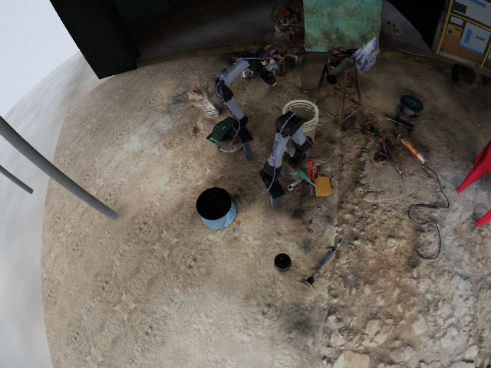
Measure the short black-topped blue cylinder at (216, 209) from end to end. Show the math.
True size: about 28.8 cm
Opposite edges: (206, 189), (225, 226)
Size in pixels = sqrt((225 - 206)^2 + (226 - 189)^2) = 42 px
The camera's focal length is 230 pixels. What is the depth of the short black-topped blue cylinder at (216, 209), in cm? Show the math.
Depth = focal length * true size / size in pixels = 230 * 28.8 / 42 = 157.7 cm
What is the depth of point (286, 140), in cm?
109.0
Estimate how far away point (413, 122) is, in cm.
170.7
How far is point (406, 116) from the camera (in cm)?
174.2
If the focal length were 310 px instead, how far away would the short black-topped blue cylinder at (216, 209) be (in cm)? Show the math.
Depth = focal length * true size / size in pixels = 310 * 28.8 / 42 = 212.6 cm
